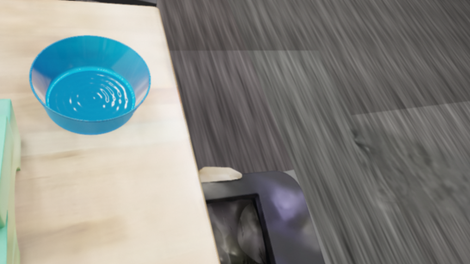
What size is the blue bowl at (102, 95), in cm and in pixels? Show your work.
Real size ~ 12.0 cm
Opposite edges: (46, 112), (135, 51)
Apparent size = sqrt((135 - 46)**2 + (112 - 51)**2) = 108 px
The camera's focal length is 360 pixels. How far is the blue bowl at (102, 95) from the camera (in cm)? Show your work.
Distance from the camera = focal length * real size / apparent size = 360 * 12.0 / 108 = 40.0 cm
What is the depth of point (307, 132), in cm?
184.7
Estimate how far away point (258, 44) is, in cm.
209.2
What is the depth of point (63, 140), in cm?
39.4
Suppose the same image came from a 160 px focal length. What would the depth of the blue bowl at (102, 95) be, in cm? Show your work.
Distance from the camera = focal length * real size / apparent size = 160 * 12.0 / 108 = 17.8 cm
